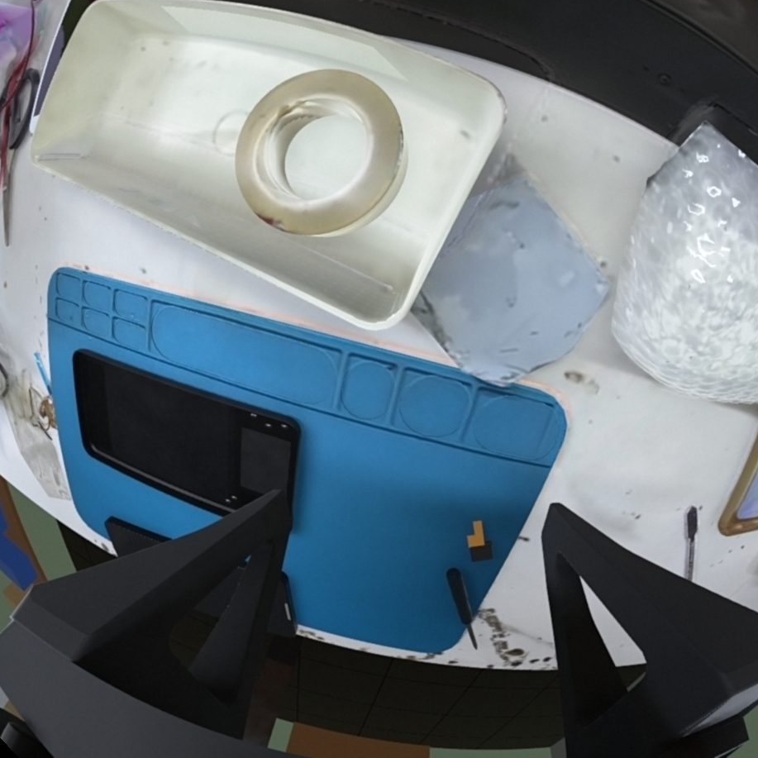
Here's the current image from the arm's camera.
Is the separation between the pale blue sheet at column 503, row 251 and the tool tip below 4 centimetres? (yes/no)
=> no
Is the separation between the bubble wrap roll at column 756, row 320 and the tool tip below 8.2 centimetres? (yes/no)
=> no
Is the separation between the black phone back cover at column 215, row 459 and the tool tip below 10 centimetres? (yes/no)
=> no
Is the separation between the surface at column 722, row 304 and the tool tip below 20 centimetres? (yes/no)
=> yes
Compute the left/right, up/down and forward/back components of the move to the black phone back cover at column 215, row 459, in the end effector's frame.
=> left: 10.7 centimetres, down: 3.3 centimetres and forward: 6.3 centimetres
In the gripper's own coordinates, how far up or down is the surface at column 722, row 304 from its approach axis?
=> up: 6.2 centimetres
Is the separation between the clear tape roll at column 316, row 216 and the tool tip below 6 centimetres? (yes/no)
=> no
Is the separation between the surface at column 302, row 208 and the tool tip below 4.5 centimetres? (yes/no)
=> no
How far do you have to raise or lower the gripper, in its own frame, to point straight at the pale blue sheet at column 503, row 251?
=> up: 6.6 centimetres
